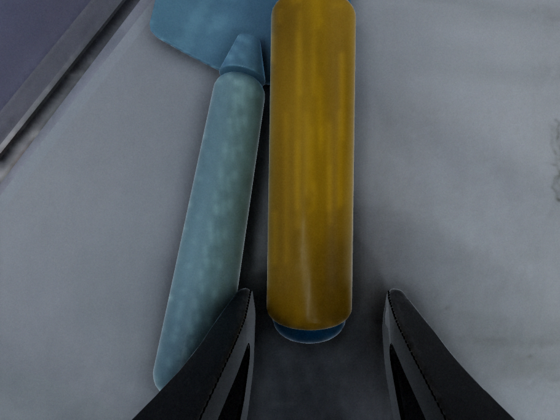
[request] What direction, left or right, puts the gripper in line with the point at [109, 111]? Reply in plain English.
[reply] With the gripper as reference, the point at [109, 111] sits to the left.
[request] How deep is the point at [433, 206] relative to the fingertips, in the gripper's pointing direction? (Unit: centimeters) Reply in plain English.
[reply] The approach depth from the fingertips to the point at [433, 206] is about 2.6 cm.
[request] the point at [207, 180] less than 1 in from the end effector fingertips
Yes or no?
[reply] No
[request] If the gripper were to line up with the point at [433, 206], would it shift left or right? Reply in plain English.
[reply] In this image, the point at [433, 206] sits on the gripper's right.
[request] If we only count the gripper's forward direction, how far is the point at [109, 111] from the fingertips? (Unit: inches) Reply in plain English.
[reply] Only counting the approach direction, the point at [109, 111] is forward of the fingertip plane by 1.9 in.
